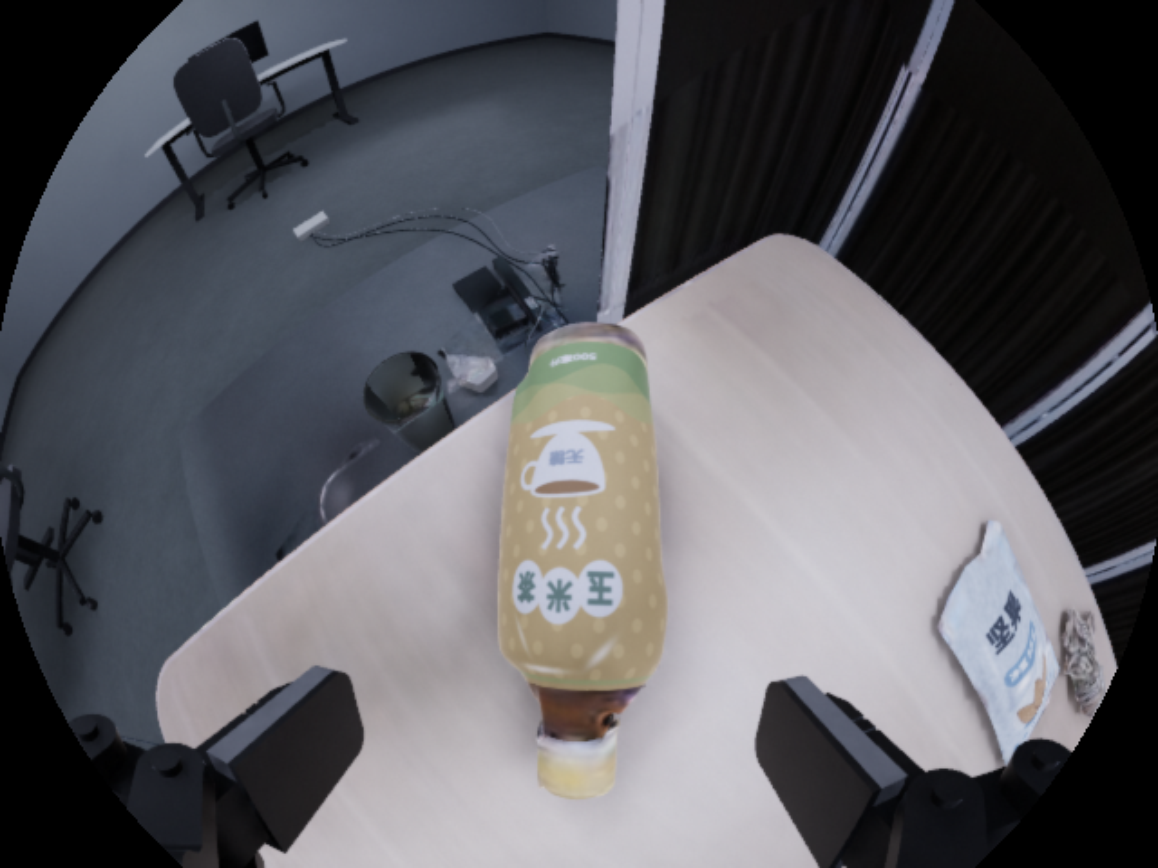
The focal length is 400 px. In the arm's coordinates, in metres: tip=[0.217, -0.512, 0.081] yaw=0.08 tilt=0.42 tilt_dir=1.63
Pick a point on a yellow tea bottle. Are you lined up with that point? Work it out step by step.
Yellow tea bottle: pixel (561, 575)
Spot straight below the gripper: (563, 678)
Gap right in the picture ~ 0.000 m
Gap up in the picture ~ 0.036 m
Picture right, in the arm's axes = (cos(yaw), sin(yaw)) = (cos(0.08), sin(0.08)) = (0.997, 0.080)
Picture up, in the arm's axes = (-sin(yaw), cos(yaw)) = (-0.080, 0.997)
Move = gap right * picture right + gap up * picture up = 0.000 * (0.997, 0.080) + 0.036 * (-0.080, 0.997) = (-0.003, 0.036) m
Goal = tip + move = (0.217, -0.512) + (-0.003, 0.036) = (0.214, -0.476) m
Distance to move = sqrt((-0.003)**2 + 0.036**2) = 0.036 m
Lined up (within 0.02 m)? 0.036 >= 0.02, so no
